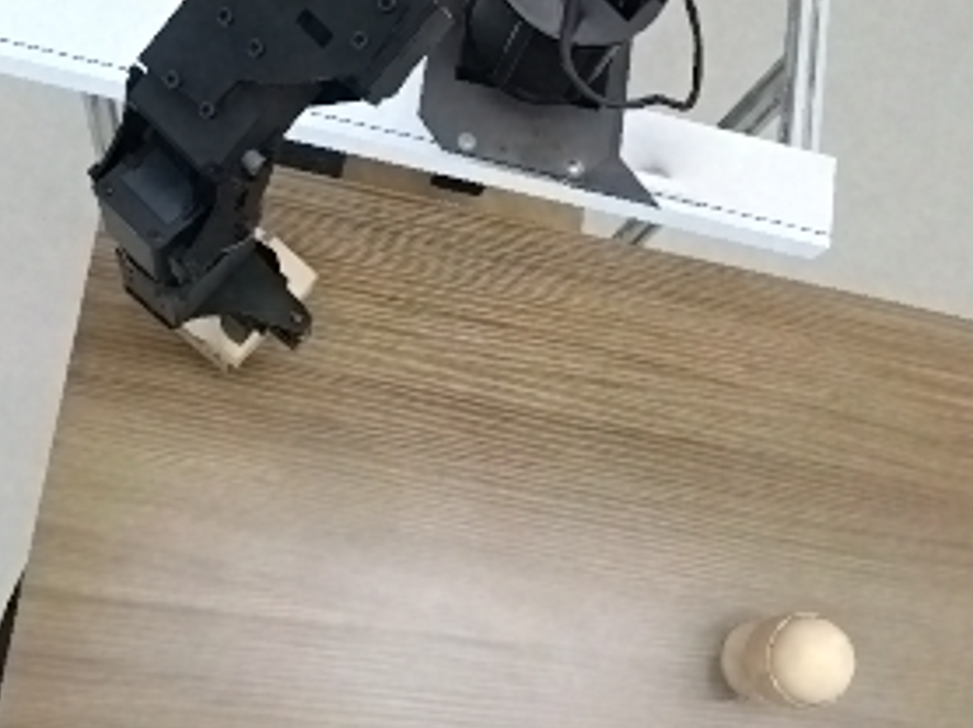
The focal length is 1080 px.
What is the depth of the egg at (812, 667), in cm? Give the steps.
True size ≈ 4.1 cm
Endpoints: (812, 616), (812, 702)
Size in pixels = 702 - 616 = 86 px
Depth = focal length · true size / size in pixels = 1080 · 4.1 / 86 = 51.5 cm
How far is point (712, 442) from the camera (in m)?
0.603
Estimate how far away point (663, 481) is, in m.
0.593
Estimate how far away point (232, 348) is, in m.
0.523
